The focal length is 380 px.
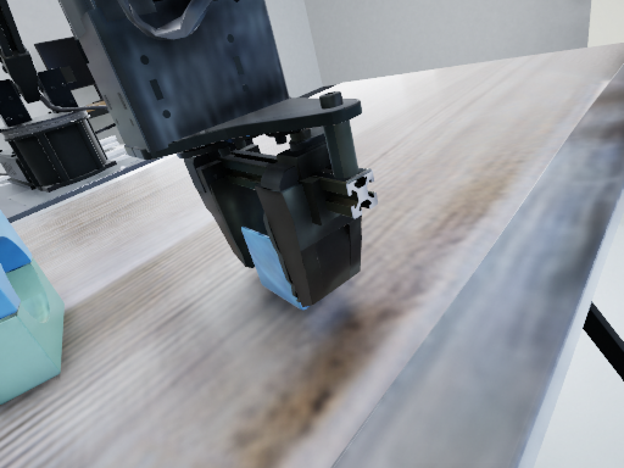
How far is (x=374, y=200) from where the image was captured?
0.335ft

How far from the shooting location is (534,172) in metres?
0.200

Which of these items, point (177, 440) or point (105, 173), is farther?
point (105, 173)

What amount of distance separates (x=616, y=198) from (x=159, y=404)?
0.183 meters

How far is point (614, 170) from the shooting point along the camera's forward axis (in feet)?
0.547

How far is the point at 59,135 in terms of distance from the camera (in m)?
0.440

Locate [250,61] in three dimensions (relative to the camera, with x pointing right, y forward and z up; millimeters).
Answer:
(-18, 109, 49)

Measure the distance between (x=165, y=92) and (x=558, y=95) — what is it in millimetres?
322

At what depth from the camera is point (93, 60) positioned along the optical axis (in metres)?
0.100

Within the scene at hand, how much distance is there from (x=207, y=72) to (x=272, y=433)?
99mm

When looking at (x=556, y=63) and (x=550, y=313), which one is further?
(x=556, y=63)

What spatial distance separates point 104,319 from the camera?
176 millimetres

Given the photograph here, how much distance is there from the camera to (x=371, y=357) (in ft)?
0.388

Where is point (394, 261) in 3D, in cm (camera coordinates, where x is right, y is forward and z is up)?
(3.5, 16.0, -1.2)

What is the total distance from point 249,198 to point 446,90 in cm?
34.5

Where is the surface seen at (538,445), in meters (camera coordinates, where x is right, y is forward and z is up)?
(0.053, 0.089, -0.050)

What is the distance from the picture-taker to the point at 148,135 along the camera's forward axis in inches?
3.83

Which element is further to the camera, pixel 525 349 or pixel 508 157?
pixel 508 157

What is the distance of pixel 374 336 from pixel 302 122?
74 mm

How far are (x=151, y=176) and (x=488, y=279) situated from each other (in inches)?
14.53

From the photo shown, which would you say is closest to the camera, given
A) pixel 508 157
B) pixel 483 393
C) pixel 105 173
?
pixel 483 393

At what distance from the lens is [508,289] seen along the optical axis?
11.7cm

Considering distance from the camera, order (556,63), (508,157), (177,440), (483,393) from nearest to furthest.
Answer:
(483,393), (177,440), (508,157), (556,63)
